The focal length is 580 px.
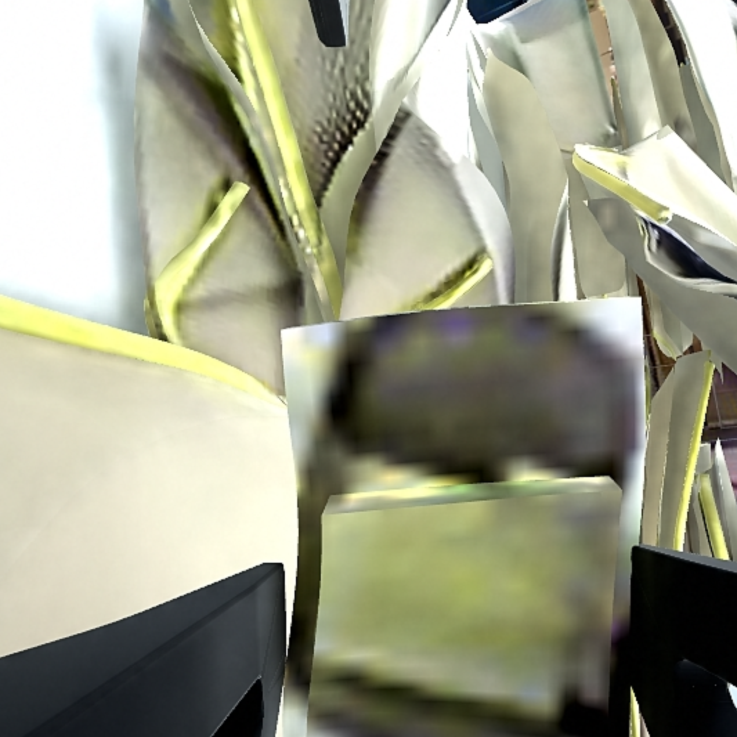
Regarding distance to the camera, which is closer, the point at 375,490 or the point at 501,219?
the point at 375,490

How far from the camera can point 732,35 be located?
567 mm

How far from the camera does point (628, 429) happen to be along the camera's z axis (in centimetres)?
6.9

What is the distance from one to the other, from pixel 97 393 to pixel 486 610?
16.8 centimetres

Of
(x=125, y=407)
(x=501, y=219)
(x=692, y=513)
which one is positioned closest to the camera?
(x=125, y=407)

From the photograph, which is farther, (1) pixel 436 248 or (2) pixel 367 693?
(1) pixel 436 248

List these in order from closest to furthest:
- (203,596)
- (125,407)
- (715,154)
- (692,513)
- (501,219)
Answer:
(203,596) → (125,407) → (501,219) → (692,513) → (715,154)

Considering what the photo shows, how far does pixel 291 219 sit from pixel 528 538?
0.749 feet

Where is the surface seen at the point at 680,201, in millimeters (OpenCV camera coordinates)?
(238, -127, 432)

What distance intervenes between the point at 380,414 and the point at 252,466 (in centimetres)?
18.4

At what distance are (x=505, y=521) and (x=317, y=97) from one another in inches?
8.51

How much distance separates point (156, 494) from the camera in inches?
7.89

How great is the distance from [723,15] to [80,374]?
0.704 metres

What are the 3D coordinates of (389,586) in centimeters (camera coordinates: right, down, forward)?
(0.2, 2.5, 6.8)

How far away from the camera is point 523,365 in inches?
2.70

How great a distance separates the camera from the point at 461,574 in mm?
67

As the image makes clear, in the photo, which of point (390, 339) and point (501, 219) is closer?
point (390, 339)

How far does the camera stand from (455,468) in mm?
71

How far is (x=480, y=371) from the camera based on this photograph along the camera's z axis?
0.227 ft

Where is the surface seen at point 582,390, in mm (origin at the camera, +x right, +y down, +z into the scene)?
(25, 3, 68)

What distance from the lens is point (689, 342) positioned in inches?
30.21

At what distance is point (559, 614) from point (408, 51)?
0.247 metres

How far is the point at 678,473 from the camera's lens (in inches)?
14.14
